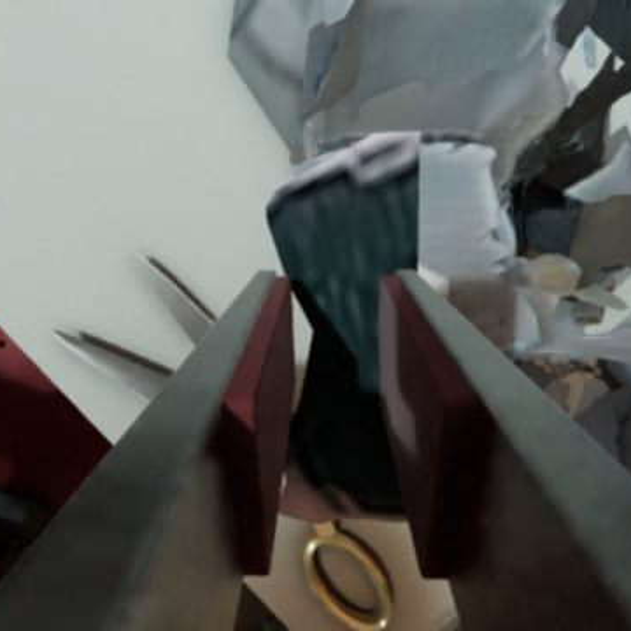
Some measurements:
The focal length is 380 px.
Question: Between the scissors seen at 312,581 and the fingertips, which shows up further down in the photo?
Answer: In the photo, the scissors seen at 312,581 appears further down.

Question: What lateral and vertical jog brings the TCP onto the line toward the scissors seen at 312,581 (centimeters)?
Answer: To center the scissors seen at 312,581 on the tool axis, the gripper moves 0.7 centimeters left and 16.4 centimeters down.

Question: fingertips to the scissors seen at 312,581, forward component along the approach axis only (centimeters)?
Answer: The along-axis distance from the fingertips to the scissors seen at 312,581 works out to 5.9 centimeters.

